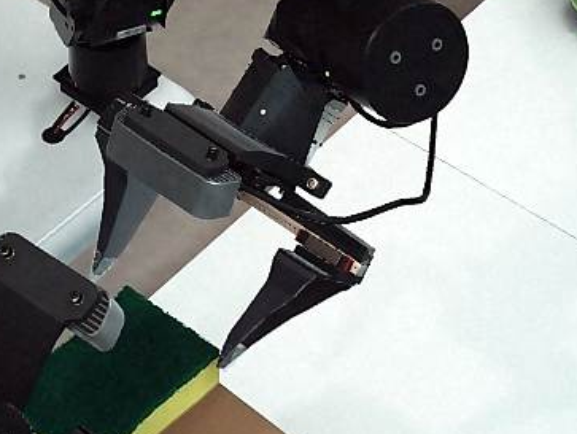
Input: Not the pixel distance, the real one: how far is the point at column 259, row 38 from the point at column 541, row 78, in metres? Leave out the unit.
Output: 1.18
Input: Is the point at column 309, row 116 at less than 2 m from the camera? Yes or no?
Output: yes
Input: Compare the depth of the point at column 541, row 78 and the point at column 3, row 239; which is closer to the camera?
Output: point at column 3, row 239
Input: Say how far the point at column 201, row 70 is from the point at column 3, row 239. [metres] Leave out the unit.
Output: 1.70
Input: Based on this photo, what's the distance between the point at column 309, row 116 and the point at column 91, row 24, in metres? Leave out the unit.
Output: 0.40
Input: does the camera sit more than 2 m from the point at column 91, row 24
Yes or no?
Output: no
